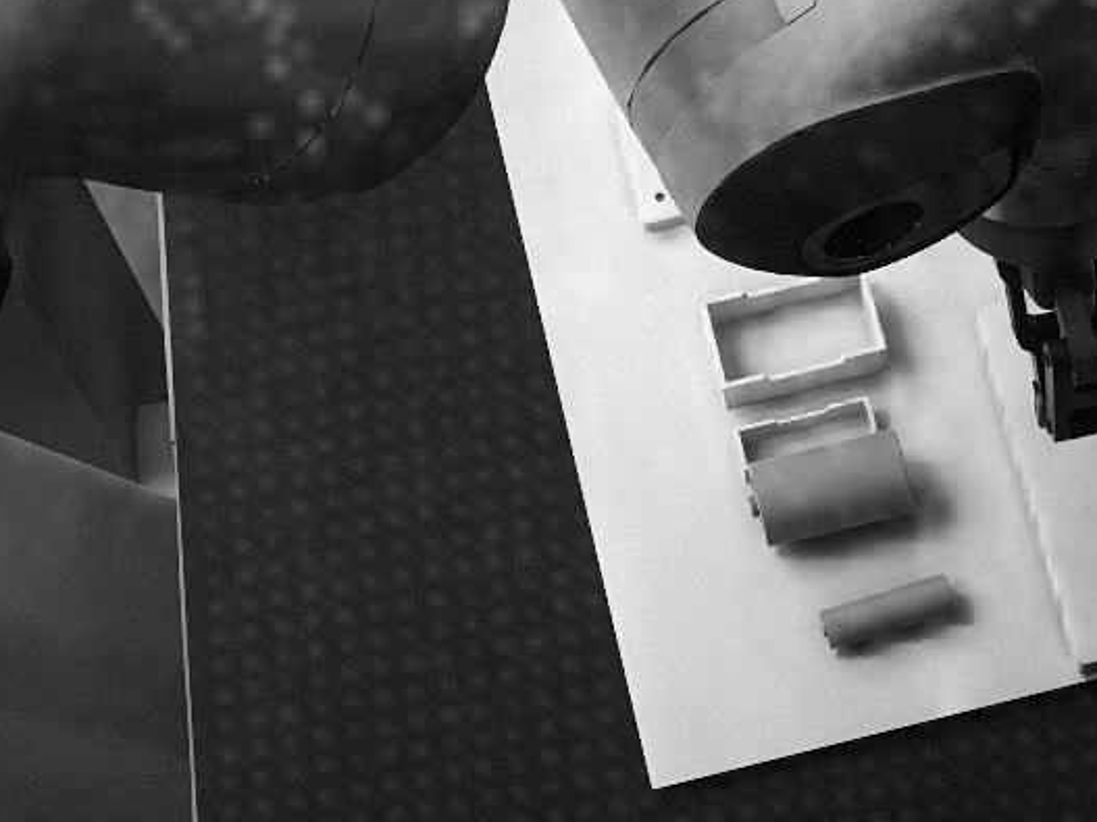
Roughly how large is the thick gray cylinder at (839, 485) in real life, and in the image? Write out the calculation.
Real size ≈ 6.1 cm
Edges: (750, 507), (905, 469)
Apparent size = √((905 - 750)² + (507 - 469)²) = 160 px
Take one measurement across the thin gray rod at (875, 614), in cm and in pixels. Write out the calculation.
Real size ≈ 5.1 cm
Edges: (822, 631), (951, 591)
Apparent size = √((951 - 822)² + (631 - 591)²) = 135 px
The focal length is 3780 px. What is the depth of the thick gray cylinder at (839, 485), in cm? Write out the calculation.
Depth = focal length × real size / apparent size = 3780 × 6.1 / 160 = 144.1 cm
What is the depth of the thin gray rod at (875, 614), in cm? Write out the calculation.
Depth = focal length × real size / apparent size = 3780 × 5.1 / 135 = 142.8 cm
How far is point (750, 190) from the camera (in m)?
1.11
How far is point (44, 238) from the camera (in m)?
1.93
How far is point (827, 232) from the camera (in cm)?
111.8
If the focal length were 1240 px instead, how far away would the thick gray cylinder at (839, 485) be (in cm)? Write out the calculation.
Depth = focal length × real size / apparent size = 1240 × 6.1 / 160 = 47.3 cm
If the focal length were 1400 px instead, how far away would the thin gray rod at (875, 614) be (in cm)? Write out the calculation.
Depth = focal length × real size / apparent size = 1400 × 5.1 / 135 = 52.9 cm
